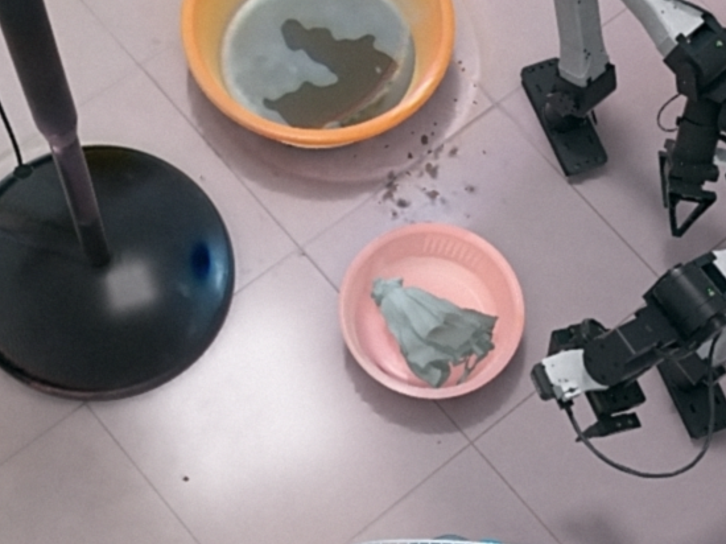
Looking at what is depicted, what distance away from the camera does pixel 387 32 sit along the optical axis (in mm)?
2280

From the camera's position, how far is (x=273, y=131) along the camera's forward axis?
2.09m

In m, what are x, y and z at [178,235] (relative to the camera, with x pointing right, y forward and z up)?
(-0.274, 2.095, 0.053)

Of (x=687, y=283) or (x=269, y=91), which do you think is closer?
(x=687, y=283)

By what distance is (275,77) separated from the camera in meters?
2.24

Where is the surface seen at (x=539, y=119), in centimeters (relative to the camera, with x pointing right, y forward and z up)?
(28.1, 226.9, 24.1)

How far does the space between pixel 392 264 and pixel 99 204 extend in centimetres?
44.7

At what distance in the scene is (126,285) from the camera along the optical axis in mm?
2050

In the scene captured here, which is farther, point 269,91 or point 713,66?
point 269,91

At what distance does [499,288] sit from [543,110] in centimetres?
32.1

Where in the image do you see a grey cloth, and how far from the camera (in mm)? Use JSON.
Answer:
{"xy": [429, 351], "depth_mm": 2035}

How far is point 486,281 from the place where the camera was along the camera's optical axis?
212.5 cm

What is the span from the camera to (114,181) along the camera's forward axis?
212.4 cm

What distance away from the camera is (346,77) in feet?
7.36

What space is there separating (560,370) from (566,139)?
675 mm

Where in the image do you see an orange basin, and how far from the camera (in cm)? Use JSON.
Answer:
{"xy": [345, 58], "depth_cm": 225.6}

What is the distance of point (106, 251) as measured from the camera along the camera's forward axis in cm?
203.0

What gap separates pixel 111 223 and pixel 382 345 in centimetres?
43.9

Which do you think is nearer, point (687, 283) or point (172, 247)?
point (687, 283)
